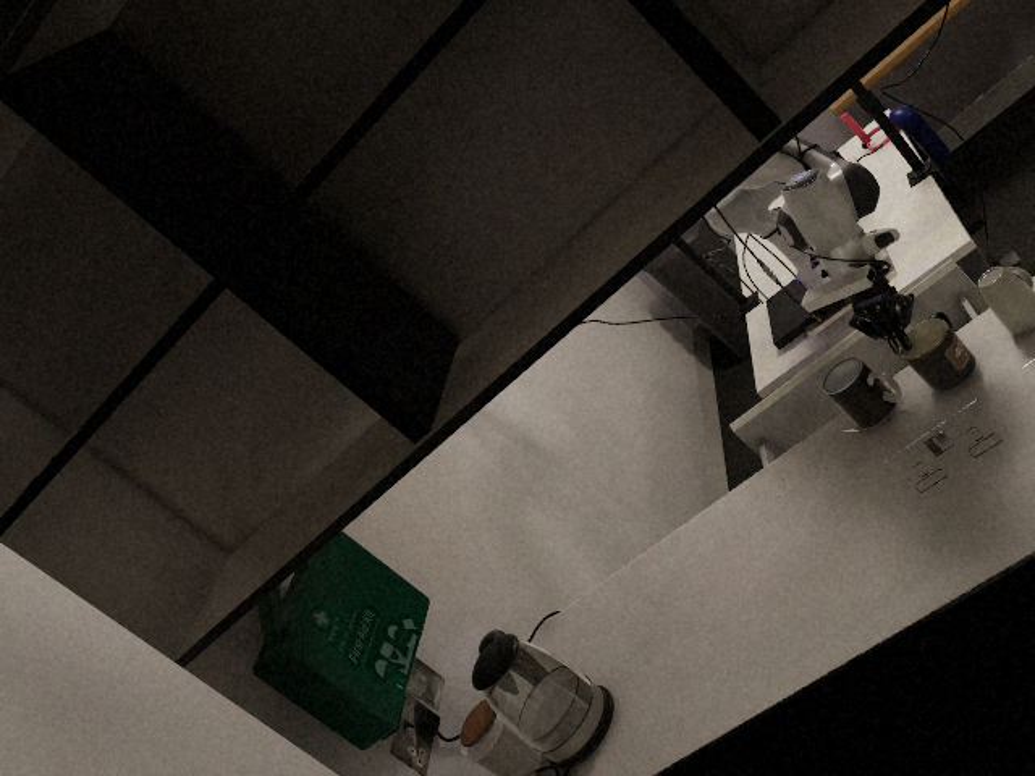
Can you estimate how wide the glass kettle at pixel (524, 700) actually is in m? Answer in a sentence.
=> The estimated width of the glass kettle at pixel (524, 700) is 0.15 meters.
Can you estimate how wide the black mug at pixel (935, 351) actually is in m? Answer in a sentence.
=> The estimated width of the black mug at pixel (935, 351) is 0.09 meters.
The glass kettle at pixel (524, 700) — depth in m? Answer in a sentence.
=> The camera sees the glass kettle at pixel (524, 700) at a depth of 1.81 meters.
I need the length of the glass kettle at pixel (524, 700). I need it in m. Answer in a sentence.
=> The real-world length of the glass kettle at pixel (524, 700) comes to approximately 0.25 meters.
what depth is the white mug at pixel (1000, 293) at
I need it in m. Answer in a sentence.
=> The depth at the white mug at pixel (1000, 293) is 1.70 meters.
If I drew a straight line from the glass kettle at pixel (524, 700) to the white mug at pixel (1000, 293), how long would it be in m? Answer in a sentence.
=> Between the glass kettle at pixel (524, 700) and the white mug at pixel (1000, 293), the distance is 1.04 meters.
